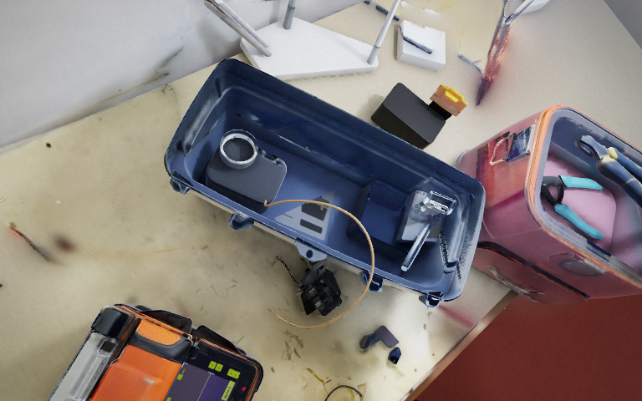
Question: Give me the range from the camera to the white slab @ x=299, y=49. Roughly is fine.
Answer: 64 centimetres.

Question: What's the z-distance of the surface at x=175, y=343 from the camera? Roughly is fine.
Answer: 39 centimetres.

Question: distance the black block @ x=410, y=113 and the white slab @ x=299, y=49
Roughly is fine.
Answer: 21 centimetres.

Question: What's the camera's distance to the black block @ x=410, y=113? Roughly is fine.
Answer: 63 centimetres.

Question: From the camera's point of view, is the blue handled wire stripper @ x=577, y=222 or the surface at x=234, y=393 farther away?
Answer: The blue handled wire stripper @ x=577, y=222.

